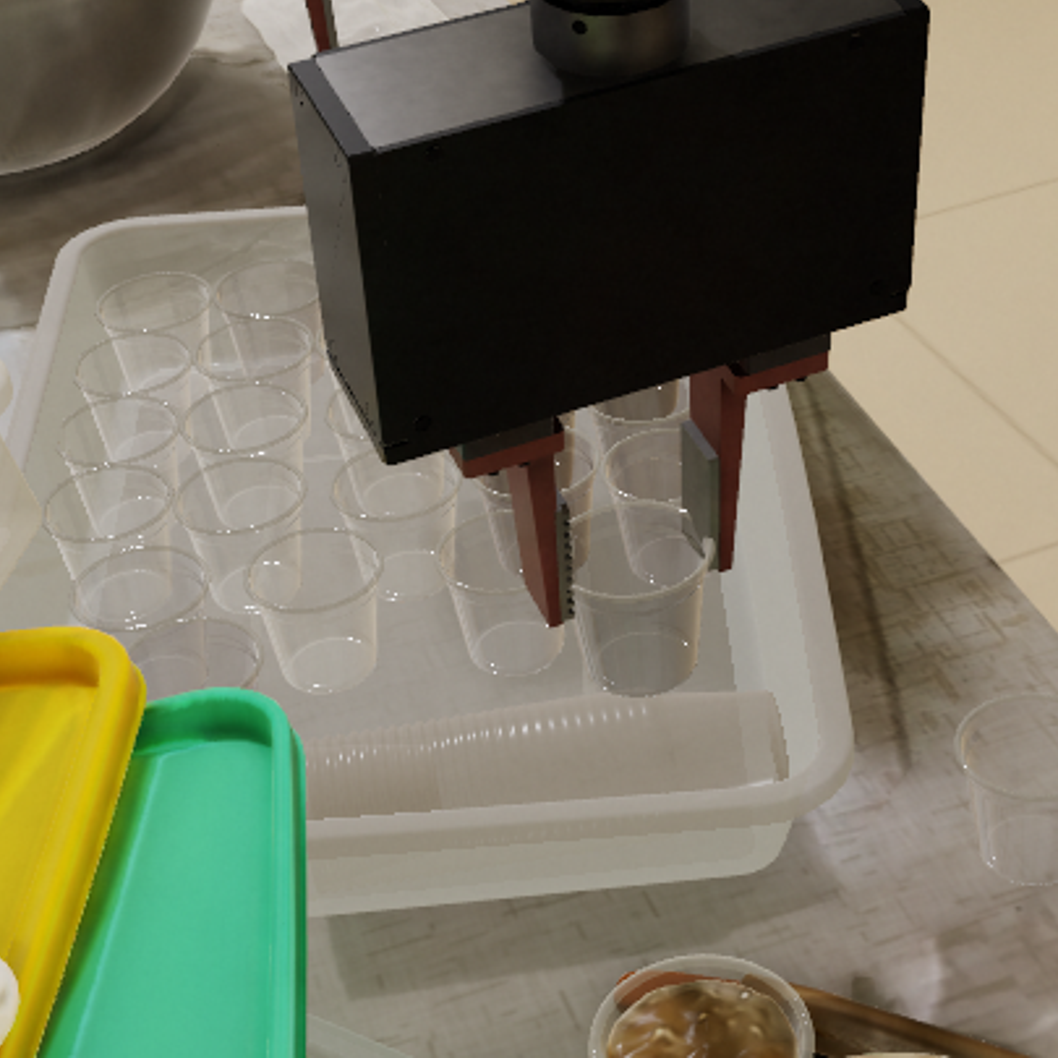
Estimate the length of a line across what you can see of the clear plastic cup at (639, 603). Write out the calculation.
True size: about 5.4 cm
Endpoints: (636, 697), (643, 501)
Size in the image = sqrt((643 - 636)^2 + (697 - 501)^2) = 196 px
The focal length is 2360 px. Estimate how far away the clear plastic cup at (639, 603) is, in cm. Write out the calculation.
Distance from the camera = focal length * true size / size in the image = 2360 * 5.4 / 196 = 65.0 cm
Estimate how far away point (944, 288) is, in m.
2.518
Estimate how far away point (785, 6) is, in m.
0.537
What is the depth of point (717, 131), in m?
0.531
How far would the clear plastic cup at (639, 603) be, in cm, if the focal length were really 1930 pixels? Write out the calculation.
Distance from the camera = focal length * true size / size in the image = 1930 * 5.4 / 196 = 53.2 cm
